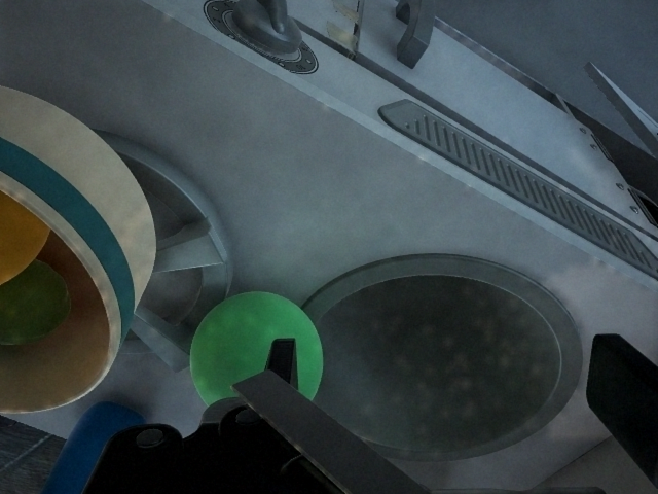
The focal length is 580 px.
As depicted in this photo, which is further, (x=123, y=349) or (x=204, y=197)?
(x=123, y=349)

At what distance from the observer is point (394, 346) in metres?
0.393

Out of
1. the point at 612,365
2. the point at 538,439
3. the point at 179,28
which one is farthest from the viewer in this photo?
the point at 538,439

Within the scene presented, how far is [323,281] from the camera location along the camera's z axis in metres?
0.294

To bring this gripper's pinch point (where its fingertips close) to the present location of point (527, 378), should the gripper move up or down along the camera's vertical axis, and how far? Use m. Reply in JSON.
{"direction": "down", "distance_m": 0.050}

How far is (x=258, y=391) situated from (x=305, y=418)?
0.013 m

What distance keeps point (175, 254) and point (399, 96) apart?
0.147m

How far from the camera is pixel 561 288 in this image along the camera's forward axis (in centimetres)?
28.4

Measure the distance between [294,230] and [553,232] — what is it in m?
0.121

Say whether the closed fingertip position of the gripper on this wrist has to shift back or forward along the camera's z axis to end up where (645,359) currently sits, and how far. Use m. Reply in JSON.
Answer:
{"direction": "back", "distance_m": 0.032}

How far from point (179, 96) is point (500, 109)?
0.776 ft

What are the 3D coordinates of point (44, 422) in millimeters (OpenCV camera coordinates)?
(-190, 117, 385)

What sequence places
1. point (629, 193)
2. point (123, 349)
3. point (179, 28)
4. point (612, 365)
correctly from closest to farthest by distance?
point (612, 365) < point (179, 28) < point (123, 349) < point (629, 193)

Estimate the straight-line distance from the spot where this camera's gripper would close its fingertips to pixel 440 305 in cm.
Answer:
21.0

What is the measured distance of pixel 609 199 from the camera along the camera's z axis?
0.376m

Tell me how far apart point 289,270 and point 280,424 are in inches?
7.66

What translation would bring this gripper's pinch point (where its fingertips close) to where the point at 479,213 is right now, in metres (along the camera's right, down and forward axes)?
(0.037, -0.045, 0.091)

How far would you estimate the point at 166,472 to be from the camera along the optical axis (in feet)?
0.334

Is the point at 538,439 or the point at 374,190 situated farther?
the point at 538,439

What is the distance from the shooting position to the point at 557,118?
1.555 feet

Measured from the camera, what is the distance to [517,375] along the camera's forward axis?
35.9cm

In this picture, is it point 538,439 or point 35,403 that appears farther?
point 538,439

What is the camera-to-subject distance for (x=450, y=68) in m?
0.403

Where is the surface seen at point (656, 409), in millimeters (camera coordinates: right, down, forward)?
(73, 36, 128)

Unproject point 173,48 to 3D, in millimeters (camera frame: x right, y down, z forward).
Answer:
(-62, -79, 230)

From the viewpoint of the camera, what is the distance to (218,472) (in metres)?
0.107

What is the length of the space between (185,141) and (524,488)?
31.2cm
